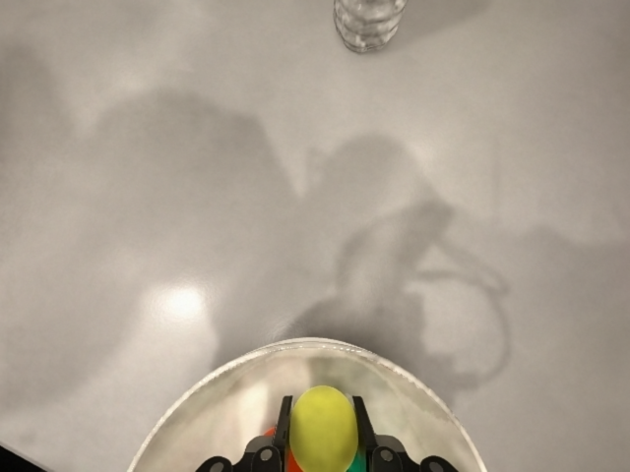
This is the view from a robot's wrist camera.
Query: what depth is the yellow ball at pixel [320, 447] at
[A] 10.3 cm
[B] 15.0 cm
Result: A
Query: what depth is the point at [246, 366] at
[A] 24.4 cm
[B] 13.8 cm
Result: B
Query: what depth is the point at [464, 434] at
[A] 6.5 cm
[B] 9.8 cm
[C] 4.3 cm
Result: B
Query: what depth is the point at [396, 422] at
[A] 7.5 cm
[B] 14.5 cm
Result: B
